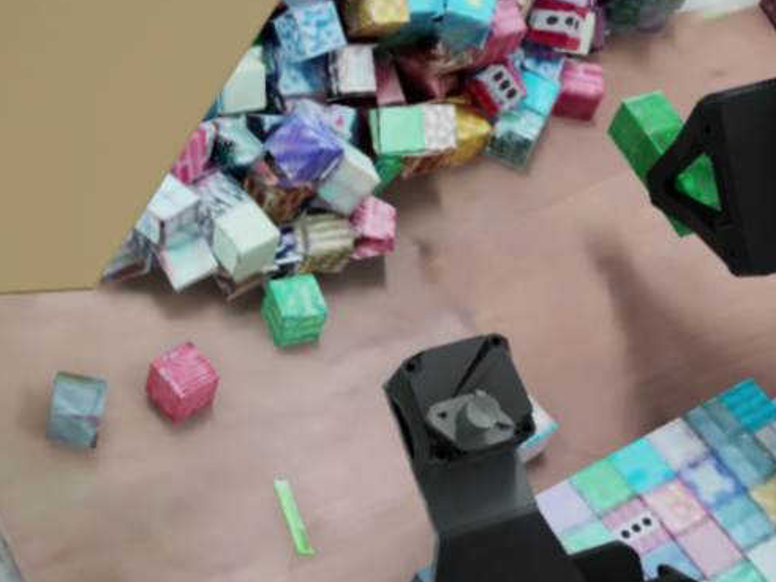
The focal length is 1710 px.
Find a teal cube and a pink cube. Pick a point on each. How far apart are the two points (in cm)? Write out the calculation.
Teal cube: at (70, 421), depth ~ 65.4 cm
Pink cube: at (168, 380), depth ~ 66.9 cm
Offset in the image plane ~ 4.0 cm
Depth offset = 66.9 - 65.4 = 1.5 cm
Distance = sqrt(offset in the image plane**2 + depth offset**2) = sqrt(4.0**2 + 1.5**2) = 4.3 cm
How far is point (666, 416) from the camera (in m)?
0.73
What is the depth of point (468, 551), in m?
0.40
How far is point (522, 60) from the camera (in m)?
0.79
